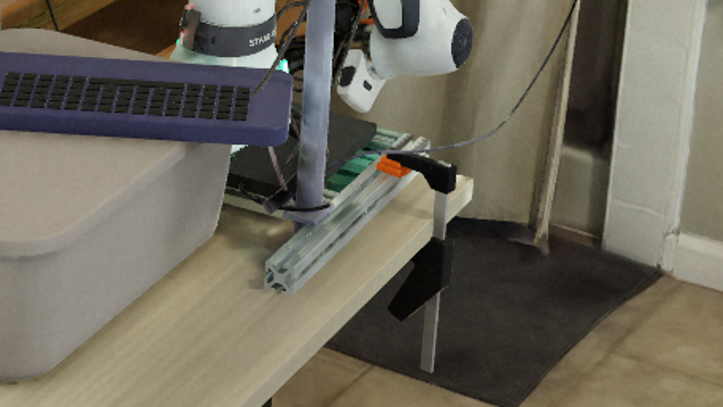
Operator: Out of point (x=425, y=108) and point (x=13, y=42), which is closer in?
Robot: It looks like point (x=13, y=42) is nearer.
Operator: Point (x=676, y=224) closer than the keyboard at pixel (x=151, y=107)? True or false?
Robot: False
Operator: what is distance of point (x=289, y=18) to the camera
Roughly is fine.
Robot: Roughly 3.8 m.
